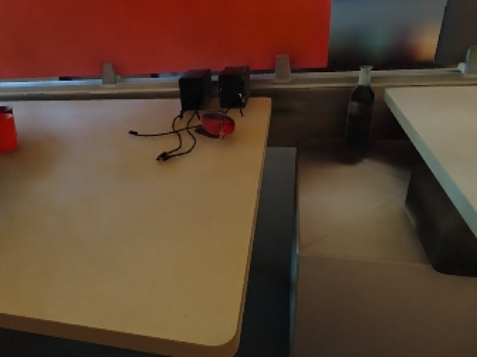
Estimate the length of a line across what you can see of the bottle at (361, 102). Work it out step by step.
True size ≈ 23.4 cm
Opposite edges: (355, 144), (367, 65)
Size in pixels = √((367 − 355)² + (144 − 65)²) = 80 px
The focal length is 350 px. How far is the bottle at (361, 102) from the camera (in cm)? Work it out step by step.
Depth = focal length × true size / size in pixels = 350 × 23.4 / 80 = 102.4 cm
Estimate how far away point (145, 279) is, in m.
0.463
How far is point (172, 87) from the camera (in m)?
1.239
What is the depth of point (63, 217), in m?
0.614
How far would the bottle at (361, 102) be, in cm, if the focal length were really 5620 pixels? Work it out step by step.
Depth = focal length × true size / size in pixels = 5620 × 23.4 / 80 = 1643.8 cm
